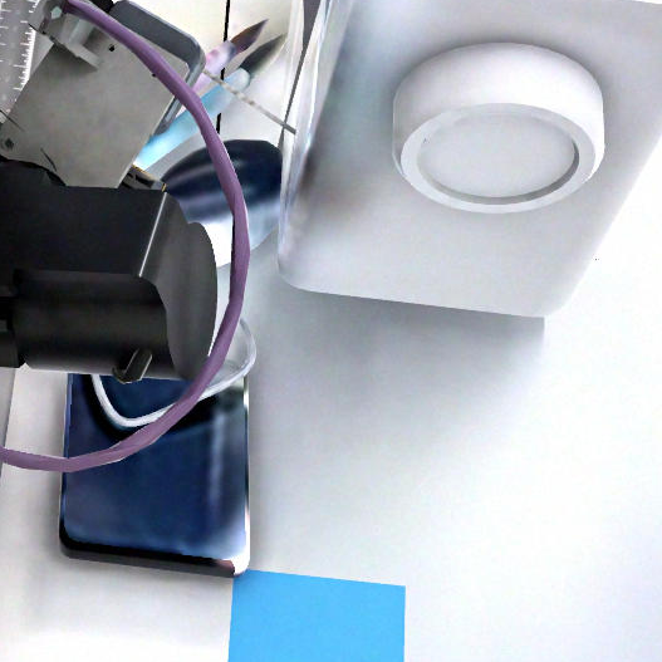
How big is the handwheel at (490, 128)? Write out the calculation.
Actual span ≈ 7.5 cm
Edges: (393, 128), (603, 128)
Span in the image = 603 - 393 = 210 px
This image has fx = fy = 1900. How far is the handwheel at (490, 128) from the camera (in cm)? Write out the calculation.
Distance = focal length × actual span / span in the image = 1900 × 7.5 / 210 = 67.9 cm
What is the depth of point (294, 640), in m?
0.77
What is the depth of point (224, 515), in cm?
78.1
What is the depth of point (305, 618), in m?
0.78
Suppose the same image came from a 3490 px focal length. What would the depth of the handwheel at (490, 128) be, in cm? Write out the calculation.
Distance = focal length × actual span / span in the image = 3490 × 7.5 / 210 = 124.6 cm
